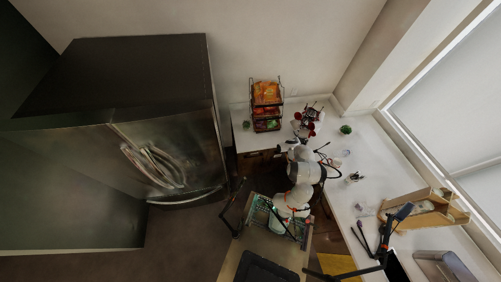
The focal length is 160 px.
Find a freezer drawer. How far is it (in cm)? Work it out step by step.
Location: (220, 191)
Opposite edges: (152, 205), (229, 190)
Apparent span = sqrt((229 - 152)**2 + (205 - 190)**2) = 78 px
Real span ~ 85.6 cm
Depth = focal length * real span / apparent span = 160 * 85.6 / 78 = 175.6 cm
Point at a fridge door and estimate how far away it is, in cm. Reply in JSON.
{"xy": [78, 143], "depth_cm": 74.4}
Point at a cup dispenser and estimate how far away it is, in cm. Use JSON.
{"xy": [427, 217], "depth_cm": 104.1}
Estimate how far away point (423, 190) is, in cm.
109.7
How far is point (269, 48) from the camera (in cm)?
144.8
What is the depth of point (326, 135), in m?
1.838
